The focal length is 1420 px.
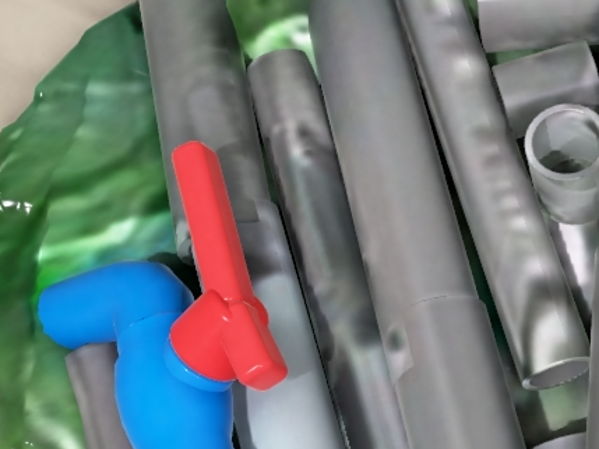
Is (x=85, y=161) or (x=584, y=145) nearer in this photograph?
(x=584, y=145)

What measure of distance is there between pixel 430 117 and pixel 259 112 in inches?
1.79

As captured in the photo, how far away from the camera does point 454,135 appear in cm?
35.6

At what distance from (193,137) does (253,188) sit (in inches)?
0.81

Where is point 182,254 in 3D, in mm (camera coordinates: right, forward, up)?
(-29, 360, -7)

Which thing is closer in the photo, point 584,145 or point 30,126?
point 584,145

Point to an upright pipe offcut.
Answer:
[587,134]

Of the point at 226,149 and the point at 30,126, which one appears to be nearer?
the point at 226,149

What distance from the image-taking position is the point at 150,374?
0.322 metres

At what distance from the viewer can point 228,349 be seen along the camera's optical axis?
0.313 meters

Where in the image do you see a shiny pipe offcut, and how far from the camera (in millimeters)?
(455, 99), 358 millimeters

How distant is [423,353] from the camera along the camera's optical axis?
32.2 centimetres

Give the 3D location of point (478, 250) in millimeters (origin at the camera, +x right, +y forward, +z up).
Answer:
(44, 348, -6)

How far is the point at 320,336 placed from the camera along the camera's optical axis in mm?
347

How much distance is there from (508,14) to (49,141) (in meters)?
0.127

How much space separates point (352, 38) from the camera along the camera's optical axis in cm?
36.4

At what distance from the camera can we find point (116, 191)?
0.380 meters

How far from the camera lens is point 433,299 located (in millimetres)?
327

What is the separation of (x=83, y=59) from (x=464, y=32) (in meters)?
0.107

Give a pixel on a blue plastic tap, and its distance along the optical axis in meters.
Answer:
(166,343), 0.325 meters

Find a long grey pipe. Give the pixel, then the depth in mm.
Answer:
[358,48], 362 mm
